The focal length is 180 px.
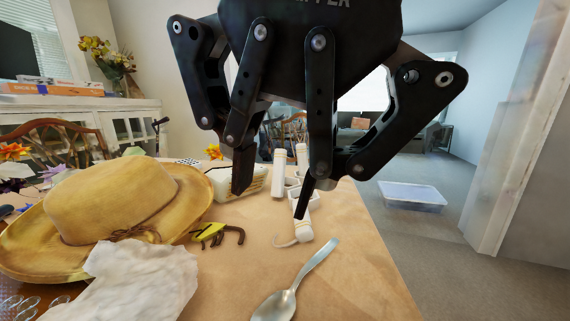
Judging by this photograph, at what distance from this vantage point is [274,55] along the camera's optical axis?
84 millimetres

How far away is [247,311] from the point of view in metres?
0.226

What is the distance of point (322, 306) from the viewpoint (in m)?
0.232

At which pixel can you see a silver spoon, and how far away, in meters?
(283, 301), 0.236 meters

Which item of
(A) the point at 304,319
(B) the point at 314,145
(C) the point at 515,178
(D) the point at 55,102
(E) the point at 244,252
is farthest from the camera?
(D) the point at 55,102

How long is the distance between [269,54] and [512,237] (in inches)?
78.45

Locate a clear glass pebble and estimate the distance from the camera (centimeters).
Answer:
(32, 299), 23.2 centimeters

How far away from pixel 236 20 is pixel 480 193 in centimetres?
192.7

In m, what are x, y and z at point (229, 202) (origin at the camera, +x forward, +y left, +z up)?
(0.484, 0.148, -0.111)

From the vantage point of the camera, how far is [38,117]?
45.18 inches

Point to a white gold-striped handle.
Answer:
(302, 233)

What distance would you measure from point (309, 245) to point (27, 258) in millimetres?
436

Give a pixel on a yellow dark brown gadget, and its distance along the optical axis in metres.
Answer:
(205,228), 0.357 metres

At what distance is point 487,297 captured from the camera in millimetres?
995

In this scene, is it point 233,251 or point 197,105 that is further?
point 233,251

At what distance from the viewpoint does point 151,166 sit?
33.9 centimetres

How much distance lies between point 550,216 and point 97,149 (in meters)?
3.182

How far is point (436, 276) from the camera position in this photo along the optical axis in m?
1.121

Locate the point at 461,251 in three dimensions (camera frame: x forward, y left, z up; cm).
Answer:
(130.9, -127.9, -65.9)

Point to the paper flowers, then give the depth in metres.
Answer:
(13, 152), 0.436 metres

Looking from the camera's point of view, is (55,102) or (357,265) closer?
(357,265)

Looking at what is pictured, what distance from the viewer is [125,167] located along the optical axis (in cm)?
32.8
